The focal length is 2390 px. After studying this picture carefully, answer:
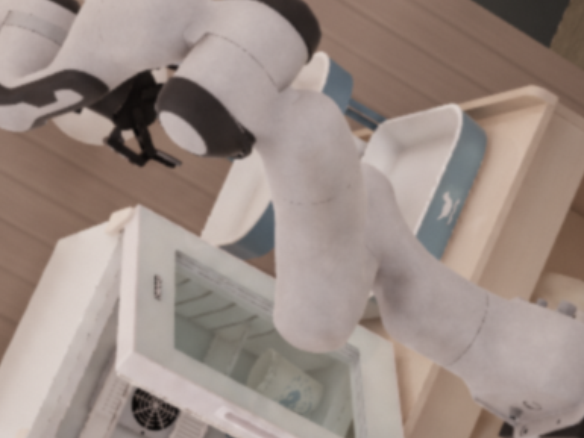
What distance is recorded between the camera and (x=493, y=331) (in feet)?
9.590

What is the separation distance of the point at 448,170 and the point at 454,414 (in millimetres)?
387

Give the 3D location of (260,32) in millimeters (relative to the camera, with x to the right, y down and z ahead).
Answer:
(-35, -206, 2646)

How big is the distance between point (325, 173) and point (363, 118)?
125.6 centimetres

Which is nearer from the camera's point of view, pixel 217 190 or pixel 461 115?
pixel 461 115

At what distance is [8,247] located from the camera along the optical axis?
3914mm

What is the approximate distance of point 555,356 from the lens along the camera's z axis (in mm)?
2882

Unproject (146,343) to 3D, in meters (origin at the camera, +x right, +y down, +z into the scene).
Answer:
(-0.191, 0.163, 3.135)

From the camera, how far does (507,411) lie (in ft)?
9.776

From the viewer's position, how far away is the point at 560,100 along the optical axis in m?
4.341

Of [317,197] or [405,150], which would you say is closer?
[317,197]

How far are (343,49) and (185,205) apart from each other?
40.8cm

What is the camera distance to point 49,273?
3.680 meters

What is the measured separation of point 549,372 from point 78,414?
96.6 cm

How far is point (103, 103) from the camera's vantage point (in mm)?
3075

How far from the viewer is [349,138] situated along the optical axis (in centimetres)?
269.6
